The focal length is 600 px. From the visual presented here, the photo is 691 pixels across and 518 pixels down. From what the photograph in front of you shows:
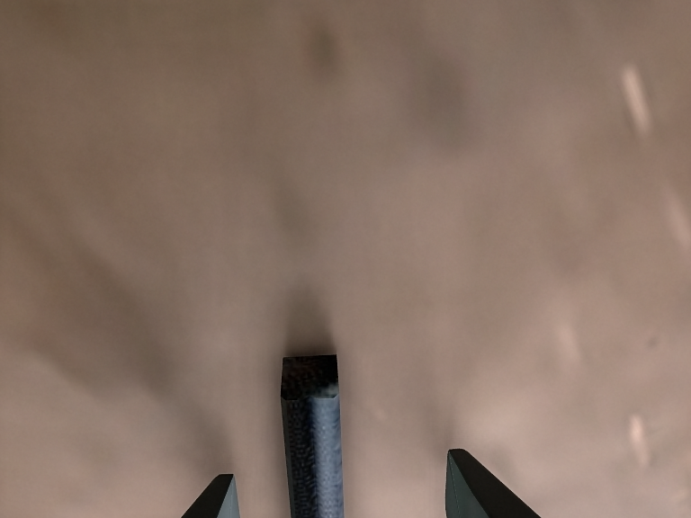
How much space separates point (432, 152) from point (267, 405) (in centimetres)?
5.3

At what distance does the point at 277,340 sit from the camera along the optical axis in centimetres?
10.3

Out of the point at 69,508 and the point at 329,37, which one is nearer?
the point at 329,37

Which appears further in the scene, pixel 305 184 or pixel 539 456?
pixel 539 456

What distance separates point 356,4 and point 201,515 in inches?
3.05

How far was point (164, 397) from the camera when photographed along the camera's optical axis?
107 millimetres

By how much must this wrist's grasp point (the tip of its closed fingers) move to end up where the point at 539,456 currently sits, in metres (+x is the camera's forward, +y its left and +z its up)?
(0.005, -0.038, 0.004)

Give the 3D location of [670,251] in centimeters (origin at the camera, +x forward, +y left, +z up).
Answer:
(10.0, -5.4, 0.1)

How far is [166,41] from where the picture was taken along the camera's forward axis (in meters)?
0.08

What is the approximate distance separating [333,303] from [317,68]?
1.48 inches

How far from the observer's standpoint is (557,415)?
0.11m

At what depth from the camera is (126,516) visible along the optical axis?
11.8cm

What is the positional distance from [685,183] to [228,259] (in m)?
0.07

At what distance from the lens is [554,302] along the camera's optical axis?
10.3 centimetres

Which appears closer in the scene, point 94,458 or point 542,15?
point 542,15

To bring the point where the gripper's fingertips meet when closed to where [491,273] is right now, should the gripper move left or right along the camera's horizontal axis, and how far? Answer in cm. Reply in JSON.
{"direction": "right", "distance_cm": 2.5}

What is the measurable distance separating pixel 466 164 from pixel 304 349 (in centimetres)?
4.1

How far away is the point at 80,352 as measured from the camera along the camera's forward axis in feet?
0.34

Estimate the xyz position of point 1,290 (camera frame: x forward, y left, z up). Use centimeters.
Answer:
(9.6, 5.5, -0.5)

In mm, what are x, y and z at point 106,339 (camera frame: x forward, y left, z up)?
(101, 40, -13)

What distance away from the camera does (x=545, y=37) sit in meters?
0.09

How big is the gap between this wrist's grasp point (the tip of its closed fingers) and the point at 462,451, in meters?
0.02

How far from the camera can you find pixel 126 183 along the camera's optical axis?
0.297 feet
